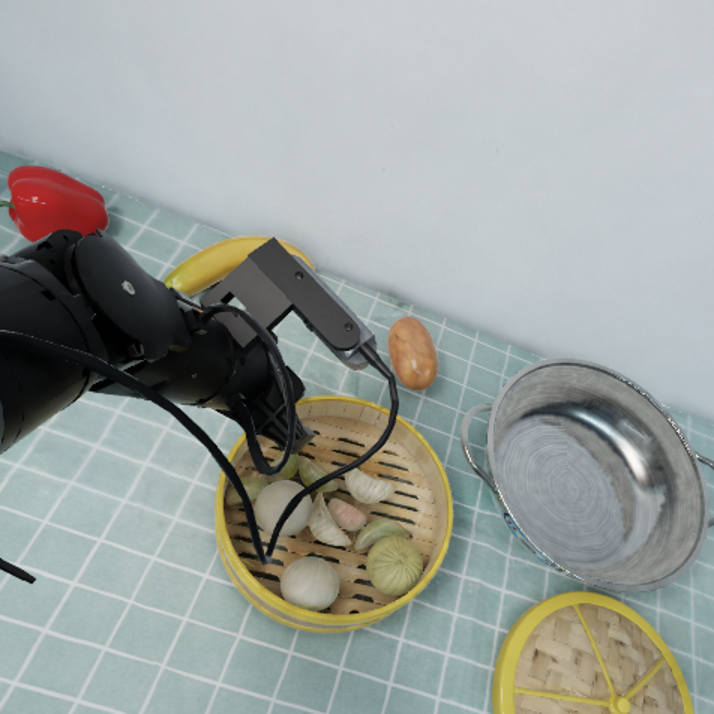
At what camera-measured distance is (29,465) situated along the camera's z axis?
496mm

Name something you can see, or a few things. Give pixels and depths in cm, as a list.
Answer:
- orange brown oval food [402,335]: 61.1 cm
- white pleated bun [303,578]: 41.1 cm
- yellow green bun [396,570]: 43.8 cm
- silver metal pot [609,494]: 60.1 cm

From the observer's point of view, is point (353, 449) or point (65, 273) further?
point (353, 449)

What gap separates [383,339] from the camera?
2.188 ft

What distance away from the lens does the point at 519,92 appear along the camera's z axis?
1.605 feet

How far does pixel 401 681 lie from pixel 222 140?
57.9 cm

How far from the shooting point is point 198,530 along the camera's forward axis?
0.489m

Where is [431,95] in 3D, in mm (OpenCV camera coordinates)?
(72, -230, 516)

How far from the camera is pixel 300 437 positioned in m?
0.356

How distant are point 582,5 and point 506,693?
1.894 ft

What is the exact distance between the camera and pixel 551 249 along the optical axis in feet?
1.944

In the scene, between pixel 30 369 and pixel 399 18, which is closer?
pixel 30 369

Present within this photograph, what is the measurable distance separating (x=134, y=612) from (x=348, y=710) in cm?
20.3

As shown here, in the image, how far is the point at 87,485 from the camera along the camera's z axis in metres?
0.495

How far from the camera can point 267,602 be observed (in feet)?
1.341

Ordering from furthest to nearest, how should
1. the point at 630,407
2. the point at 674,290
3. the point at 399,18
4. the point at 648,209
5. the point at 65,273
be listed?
the point at 630,407 → the point at 674,290 → the point at 648,209 → the point at 399,18 → the point at 65,273

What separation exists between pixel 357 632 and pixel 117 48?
598mm

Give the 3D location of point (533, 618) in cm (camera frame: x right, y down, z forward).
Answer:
(17.8, 26.6, 47.6)
